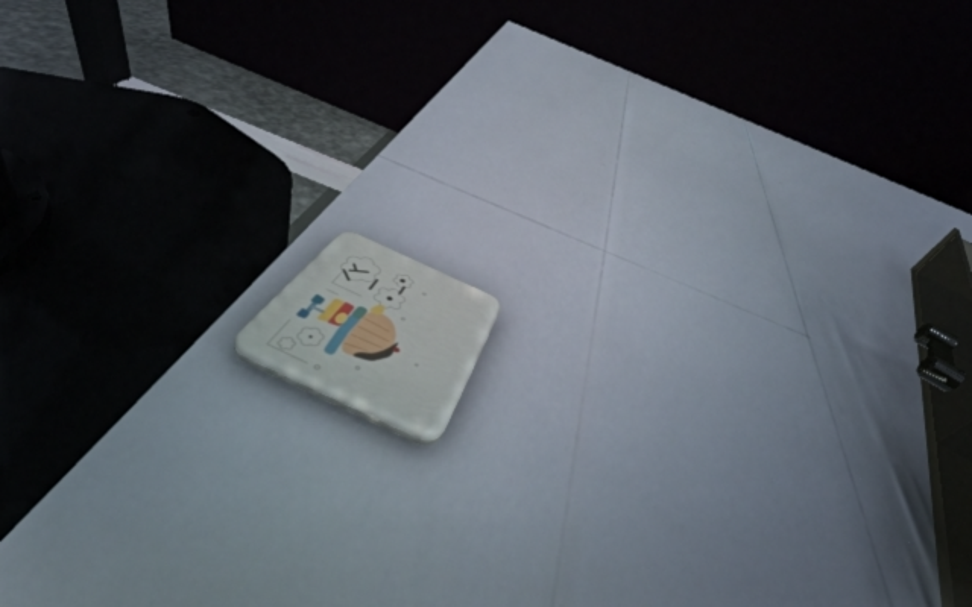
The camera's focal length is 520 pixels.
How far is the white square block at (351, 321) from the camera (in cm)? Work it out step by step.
Actual span: about 5.6 cm
Endpoints: (282, 289), (469, 376)
Span in the image = sqrt((469 - 282)^2 + (376 - 289)^2) = 206 px
Depth = focal length * actual span / span in the image = 520 * 5.6 / 206 = 14.1 cm
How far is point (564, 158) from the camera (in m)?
0.259
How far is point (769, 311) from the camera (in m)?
0.216
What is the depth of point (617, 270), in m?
0.204
